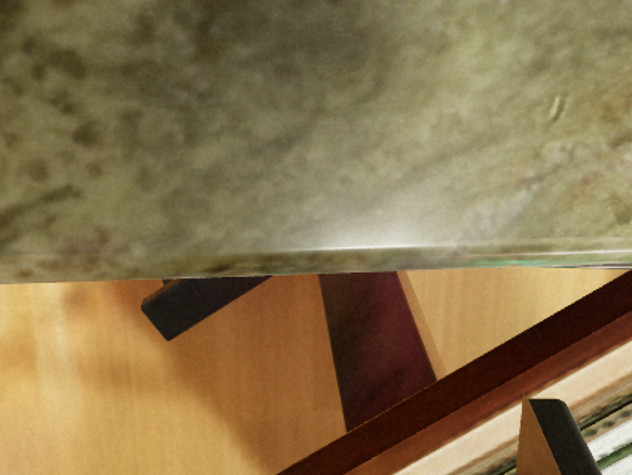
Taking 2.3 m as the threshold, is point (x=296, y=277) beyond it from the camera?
No.
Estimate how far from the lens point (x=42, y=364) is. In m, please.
1.440 m, roughly.
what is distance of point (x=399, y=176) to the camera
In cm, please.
39.4 cm, roughly.
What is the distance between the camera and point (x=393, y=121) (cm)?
That's 38.5 cm.
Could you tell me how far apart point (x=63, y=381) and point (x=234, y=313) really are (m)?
Close to 0.290 m.
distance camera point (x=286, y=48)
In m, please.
Roughly 0.372 m from the viewpoint.
